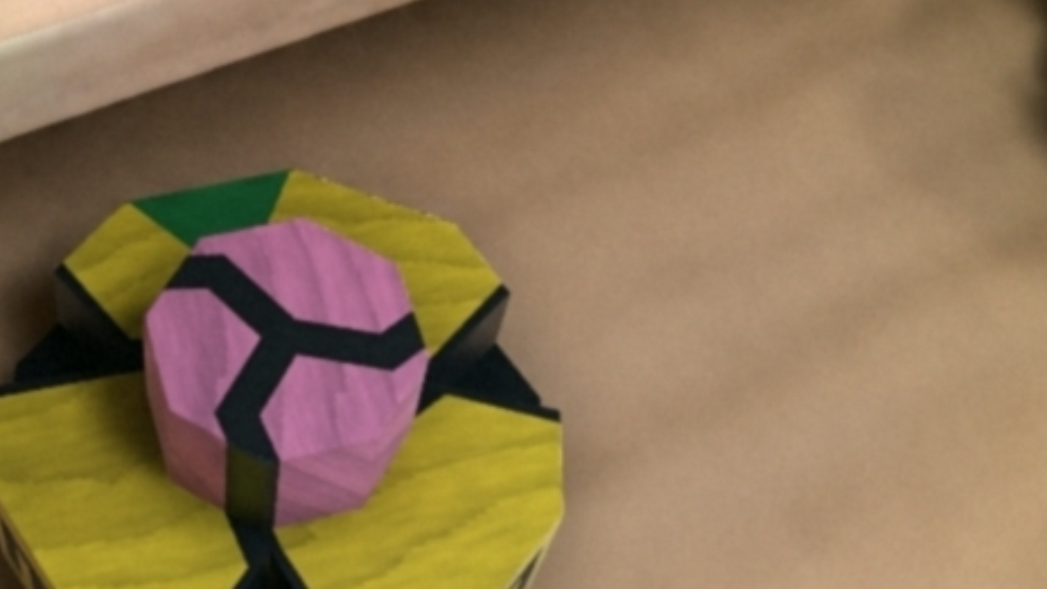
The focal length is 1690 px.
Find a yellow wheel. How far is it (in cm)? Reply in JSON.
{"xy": [213, 493], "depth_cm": 17.0}
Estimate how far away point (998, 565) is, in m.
0.197
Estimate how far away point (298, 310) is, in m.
0.165
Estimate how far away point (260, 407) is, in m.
0.161
